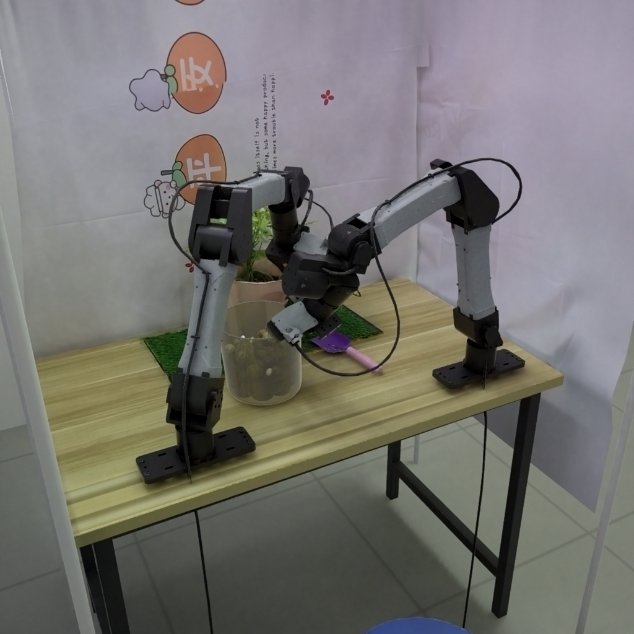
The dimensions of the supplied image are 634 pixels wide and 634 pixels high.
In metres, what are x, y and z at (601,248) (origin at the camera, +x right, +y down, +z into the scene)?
(0.560, -0.135, 1.377)

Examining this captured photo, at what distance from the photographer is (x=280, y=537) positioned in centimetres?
208.5

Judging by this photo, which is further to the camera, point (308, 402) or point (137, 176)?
point (137, 176)

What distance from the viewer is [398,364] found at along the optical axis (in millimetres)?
1527

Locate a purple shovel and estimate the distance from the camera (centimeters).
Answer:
(352, 351), 153.2 centimeters

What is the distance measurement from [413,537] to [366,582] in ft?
0.741

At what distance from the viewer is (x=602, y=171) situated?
4.298 ft

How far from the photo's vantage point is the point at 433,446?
2.470 metres

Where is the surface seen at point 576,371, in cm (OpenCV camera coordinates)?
(55.4, 11.6, 149.8)

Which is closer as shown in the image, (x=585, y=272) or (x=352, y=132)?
(x=585, y=272)

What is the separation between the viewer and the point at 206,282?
1.160 m

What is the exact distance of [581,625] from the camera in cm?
172.7

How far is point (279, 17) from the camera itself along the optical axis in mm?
1513

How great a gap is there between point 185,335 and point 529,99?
913 millimetres

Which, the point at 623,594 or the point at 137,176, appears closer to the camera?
the point at 137,176

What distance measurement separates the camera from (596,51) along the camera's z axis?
1.251 metres

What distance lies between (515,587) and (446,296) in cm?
81.5

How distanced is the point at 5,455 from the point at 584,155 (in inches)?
83.04
